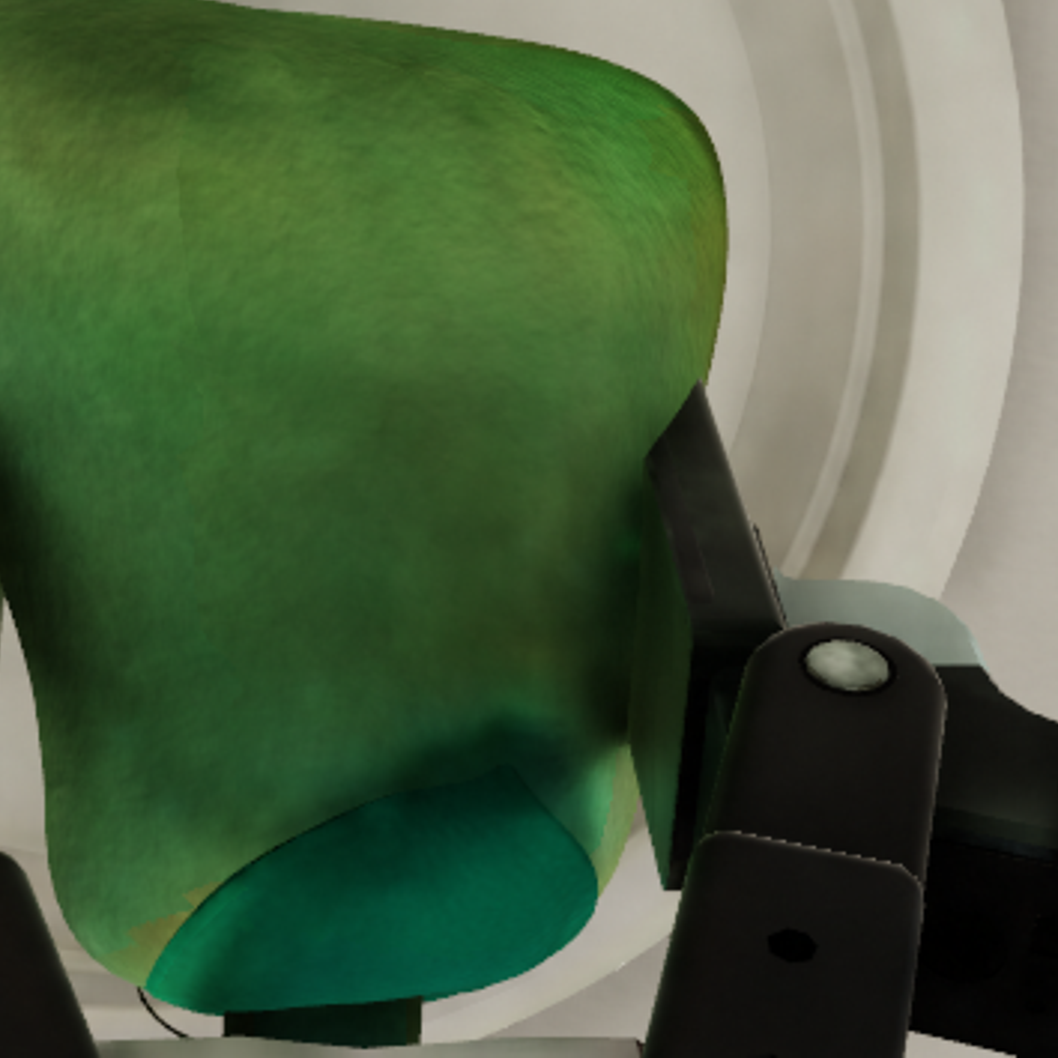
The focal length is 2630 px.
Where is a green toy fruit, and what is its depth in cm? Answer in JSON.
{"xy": [390, 464], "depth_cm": 17.0}
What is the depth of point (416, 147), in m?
0.173
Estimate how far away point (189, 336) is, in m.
0.173
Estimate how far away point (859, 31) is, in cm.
26.3
